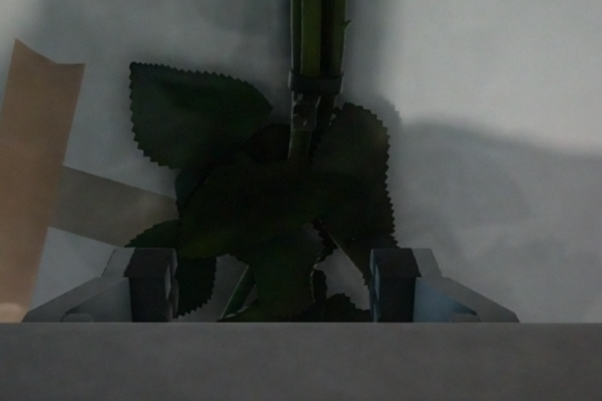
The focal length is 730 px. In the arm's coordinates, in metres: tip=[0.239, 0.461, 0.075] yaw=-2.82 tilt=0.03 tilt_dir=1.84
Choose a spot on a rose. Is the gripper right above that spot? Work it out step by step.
Rose: at (286, 186)
Going straight down, the gripper lands at: (275, 210)
Offset right in the image: about 0.003 m
Offset up in the image: about 0.005 m
Image right, in the arm's axes = (cos(yaw), sin(yaw)) = (cos(-2.82), sin(-2.82)) = (-0.949, -0.316)
Image up, in the arm's axes = (-sin(yaw), cos(yaw)) = (0.316, -0.949)
Move = offset right * image right + offset up * image up = 0.003 * (-0.949, -0.316) + 0.005 * (0.316, -0.949) = (-0.001, -0.006) m
Goal = tip + move = (0.239, 0.461) + (-0.001, -0.006) = (0.238, 0.455) m
Distance to move = sqrt((-0.001)^2 + (-0.006)^2) = 0.006 m
Lined up (within 0.02 m)? 0.006 < 0.02, so yes
